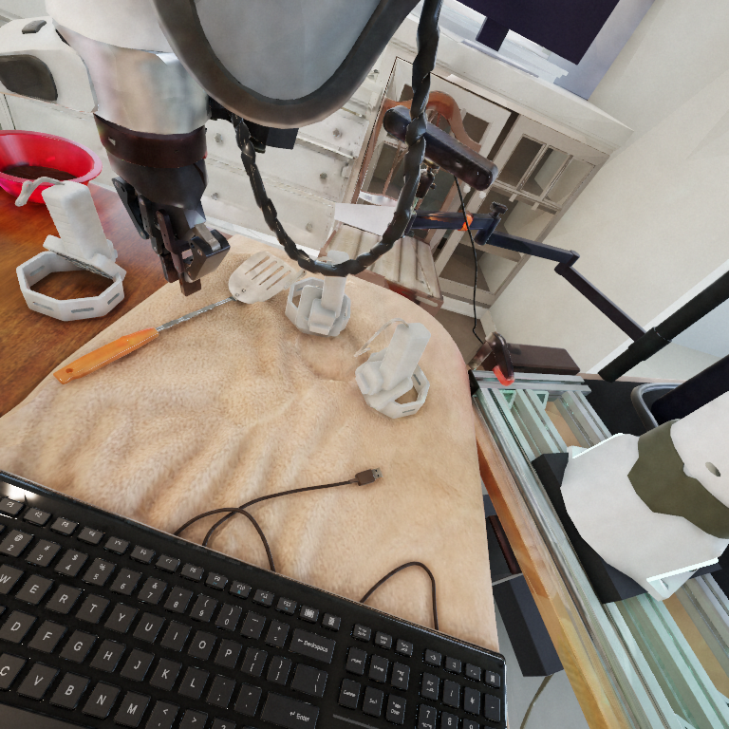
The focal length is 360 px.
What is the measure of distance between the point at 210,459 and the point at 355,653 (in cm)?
20.5

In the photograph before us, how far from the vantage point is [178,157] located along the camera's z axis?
0.893ft

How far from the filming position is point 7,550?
0.24m

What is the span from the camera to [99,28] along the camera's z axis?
0.20 metres

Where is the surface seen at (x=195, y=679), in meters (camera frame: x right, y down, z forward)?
(-0.112, 0.207, 0.239)

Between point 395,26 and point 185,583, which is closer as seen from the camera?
point 395,26

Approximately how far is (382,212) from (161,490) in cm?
143.3

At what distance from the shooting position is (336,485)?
0.38m

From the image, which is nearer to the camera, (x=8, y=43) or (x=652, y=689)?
(x=8, y=43)

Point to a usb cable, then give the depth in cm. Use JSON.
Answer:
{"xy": [370, 475], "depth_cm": 39.7}

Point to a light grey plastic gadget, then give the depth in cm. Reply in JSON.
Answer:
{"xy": [81, 227], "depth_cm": 37.8}

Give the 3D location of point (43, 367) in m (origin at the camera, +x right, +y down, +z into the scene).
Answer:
(-0.324, 0.003, 0.365)

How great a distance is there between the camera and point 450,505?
0.41 meters

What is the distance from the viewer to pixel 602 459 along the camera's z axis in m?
0.44

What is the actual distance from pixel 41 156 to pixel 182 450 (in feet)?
1.75

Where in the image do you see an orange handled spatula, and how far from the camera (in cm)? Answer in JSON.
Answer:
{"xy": [240, 289], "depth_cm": 50.9}

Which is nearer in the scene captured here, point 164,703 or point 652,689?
point 164,703

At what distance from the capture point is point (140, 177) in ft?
0.92

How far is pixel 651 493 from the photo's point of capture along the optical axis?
0.37m

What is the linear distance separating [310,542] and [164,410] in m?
0.20
